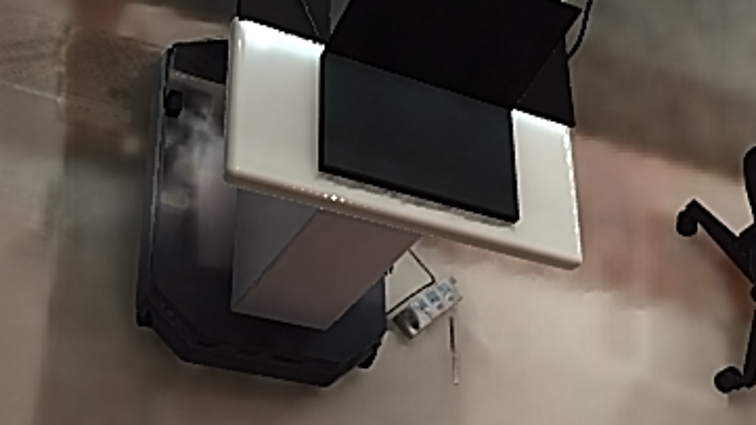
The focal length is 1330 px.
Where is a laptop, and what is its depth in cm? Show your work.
Location: (424, 40)
Edges: (324, 44), (516, 102)
Apparent size = sqrt((516 - 324)^2 + (102 - 44)^2) = 201 px
True size: about 37.5 cm
Depth = focal length * true size / apparent size = 1330 * 37.5 / 201 = 248.1 cm
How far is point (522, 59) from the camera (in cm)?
236.1
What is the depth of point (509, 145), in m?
2.405
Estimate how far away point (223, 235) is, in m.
2.735
